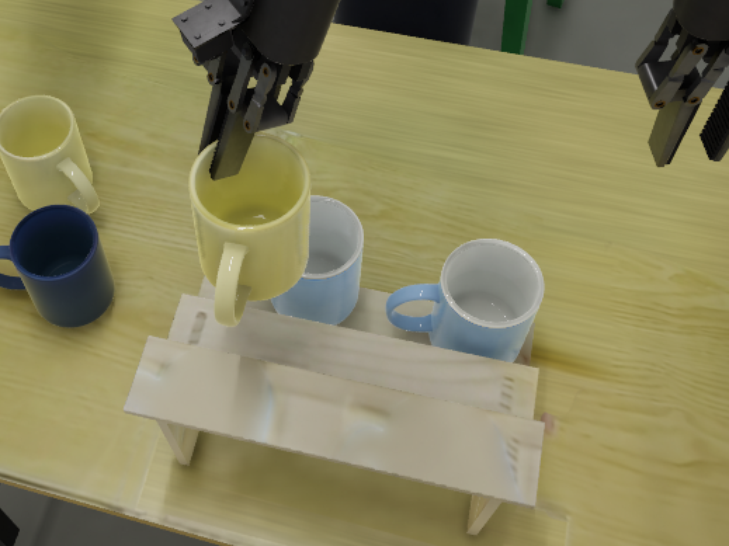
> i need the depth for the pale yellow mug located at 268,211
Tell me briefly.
About 73.2 cm from the camera.
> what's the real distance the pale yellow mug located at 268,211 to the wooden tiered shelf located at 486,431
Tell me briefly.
Around 22.2 cm, point to point.
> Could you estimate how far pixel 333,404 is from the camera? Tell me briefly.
Roughly 72.2 cm.
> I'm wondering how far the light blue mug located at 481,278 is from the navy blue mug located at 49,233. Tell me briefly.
About 39.7 cm, straight-line.
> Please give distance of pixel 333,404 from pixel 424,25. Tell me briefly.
Roughly 60.3 cm in a straight line.
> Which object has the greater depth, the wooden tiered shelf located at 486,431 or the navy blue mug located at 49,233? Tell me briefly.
My answer is the navy blue mug.
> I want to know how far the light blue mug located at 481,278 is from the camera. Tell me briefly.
I'd estimate 86.9 cm.
